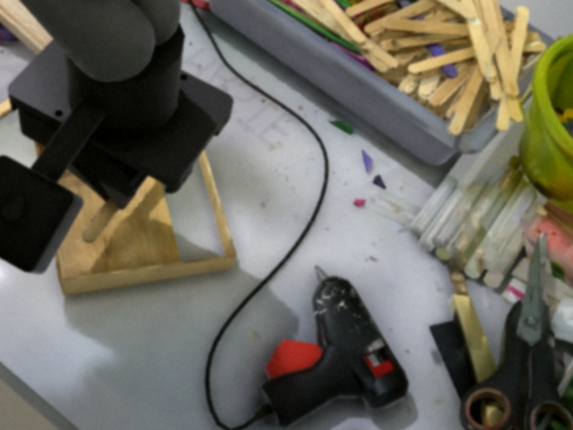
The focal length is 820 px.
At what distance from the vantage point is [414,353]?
20.42 inches

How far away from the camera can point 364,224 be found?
0.563 m

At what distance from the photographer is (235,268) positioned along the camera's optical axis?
0.526 metres

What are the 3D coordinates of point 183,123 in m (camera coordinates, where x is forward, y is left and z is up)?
(0.423, 0.054, 0.047)

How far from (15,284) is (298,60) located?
26.1 cm

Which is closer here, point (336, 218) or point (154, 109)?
point (154, 109)

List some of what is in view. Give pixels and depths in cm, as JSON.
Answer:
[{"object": "grey plastic tub", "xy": [409, 120], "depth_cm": 57.4}, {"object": "scissors", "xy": [543, 385], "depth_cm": 49.1}, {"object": "black hot glue gun", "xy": [329, 375], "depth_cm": 47.9}, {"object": "glue stick", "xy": [441, 238], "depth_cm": 54.3}]

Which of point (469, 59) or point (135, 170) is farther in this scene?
point (469, 59)

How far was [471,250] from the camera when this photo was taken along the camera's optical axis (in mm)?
556

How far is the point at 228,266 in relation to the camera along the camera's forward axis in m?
0.518

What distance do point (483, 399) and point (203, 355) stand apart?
16.8 cm

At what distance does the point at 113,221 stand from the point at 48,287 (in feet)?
0.196

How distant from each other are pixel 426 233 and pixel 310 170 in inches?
3.59

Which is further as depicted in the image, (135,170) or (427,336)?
(427,336)

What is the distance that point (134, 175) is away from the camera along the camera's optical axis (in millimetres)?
423

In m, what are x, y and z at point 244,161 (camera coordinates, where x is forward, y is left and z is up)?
(0.573, 0.029, 0.038)

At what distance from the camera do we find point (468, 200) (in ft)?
1.852

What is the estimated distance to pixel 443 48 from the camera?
581mm
